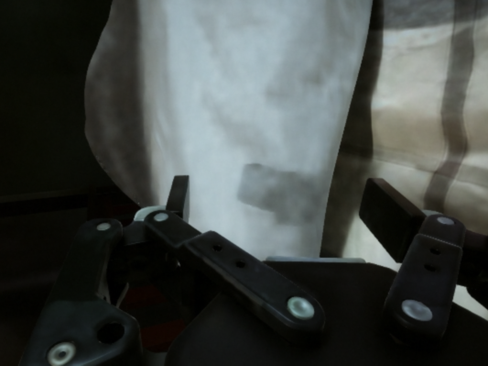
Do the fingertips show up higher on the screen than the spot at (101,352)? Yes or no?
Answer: yes
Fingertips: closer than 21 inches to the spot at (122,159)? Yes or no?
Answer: yes
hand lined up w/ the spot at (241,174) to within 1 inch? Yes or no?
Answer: yes
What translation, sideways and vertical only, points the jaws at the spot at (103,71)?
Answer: left by 5.8 inches, up by 1.3 inches
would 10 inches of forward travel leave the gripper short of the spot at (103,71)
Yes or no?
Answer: no
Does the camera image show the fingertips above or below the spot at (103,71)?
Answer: below
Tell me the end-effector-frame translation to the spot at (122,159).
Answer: left by 5.1 inches, down by 2.5 inches, forward by 7.8 inches
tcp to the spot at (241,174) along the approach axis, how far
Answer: 0.6 inches
